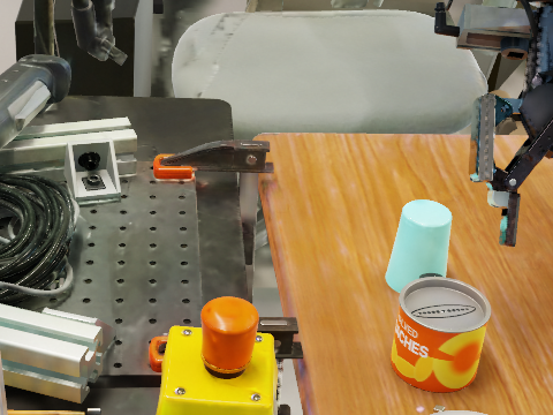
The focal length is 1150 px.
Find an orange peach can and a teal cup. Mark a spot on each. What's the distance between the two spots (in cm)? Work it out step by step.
Orange peach can: at (429, 363), depth ≈ 81.4 cm
Teal cup: at (423, 224), depth ≈ 89.2 cm
Difference across the image ≈ 9.8 cm
Depth difference = 89.2 - 81.4 = 7.8 cm
Straight-line distance = √(difference across the image² + depth difference²) = √(9.8² + 7.8²) = 12.5 cm
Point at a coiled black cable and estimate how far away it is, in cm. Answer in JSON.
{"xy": [40, 216], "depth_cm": 90.8}
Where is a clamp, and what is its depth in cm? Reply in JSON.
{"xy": [194, 159], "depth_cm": 104.3}
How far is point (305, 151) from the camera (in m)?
1.11
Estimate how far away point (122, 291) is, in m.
0.90
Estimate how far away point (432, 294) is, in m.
0.84
